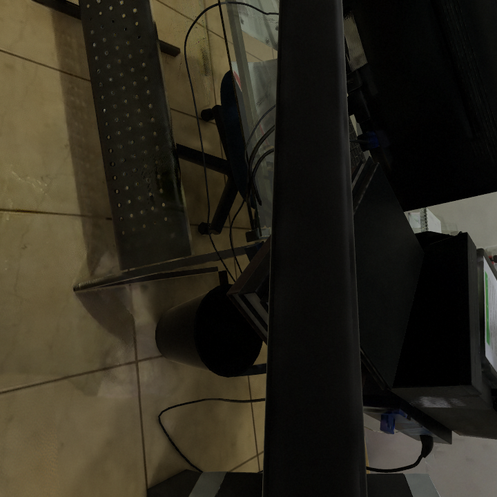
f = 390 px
Q: Move the end effector until it points at point column 319, row 39 — how far in each direction, sideways and vertical? Answer in inches.
A: right by 0.0 inches, then up by 4.0 inches
Q: Along the gripper's pointing direction, how far is the fingertip plane from point column 319, row 39? Answer in inches.
A: about 0.3 inches
